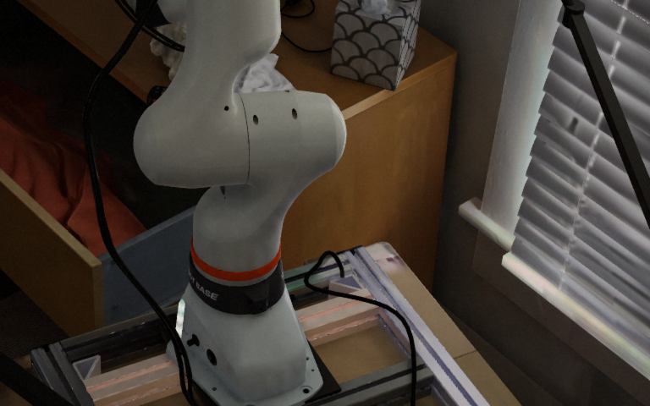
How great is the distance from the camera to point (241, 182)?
75.56 inches

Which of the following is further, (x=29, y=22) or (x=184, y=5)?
(x=29, y=22)

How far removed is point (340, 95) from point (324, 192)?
6.52 inches

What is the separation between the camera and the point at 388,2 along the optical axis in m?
2.571

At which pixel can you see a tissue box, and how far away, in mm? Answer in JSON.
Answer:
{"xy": [365, 37], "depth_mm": 2548}

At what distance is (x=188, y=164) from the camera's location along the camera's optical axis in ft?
6.149

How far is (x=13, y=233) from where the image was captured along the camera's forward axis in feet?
8.148

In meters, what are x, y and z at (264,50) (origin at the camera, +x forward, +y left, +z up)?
(1.876, 0.071, 0.179)

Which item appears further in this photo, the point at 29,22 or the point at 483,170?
the point at 29,22

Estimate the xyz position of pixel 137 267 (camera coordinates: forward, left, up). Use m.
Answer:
(2.435, 0.284, -0.098)

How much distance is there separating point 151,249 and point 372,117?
1.446ft

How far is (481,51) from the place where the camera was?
104.13 inches

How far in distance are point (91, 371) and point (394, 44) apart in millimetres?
771

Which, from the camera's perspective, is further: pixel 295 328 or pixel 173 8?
pixel 173 8

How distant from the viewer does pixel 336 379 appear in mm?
2157

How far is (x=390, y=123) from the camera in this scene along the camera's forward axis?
8.731ft

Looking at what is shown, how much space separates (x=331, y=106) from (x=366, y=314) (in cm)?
39.8

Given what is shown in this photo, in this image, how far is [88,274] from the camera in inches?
91.78
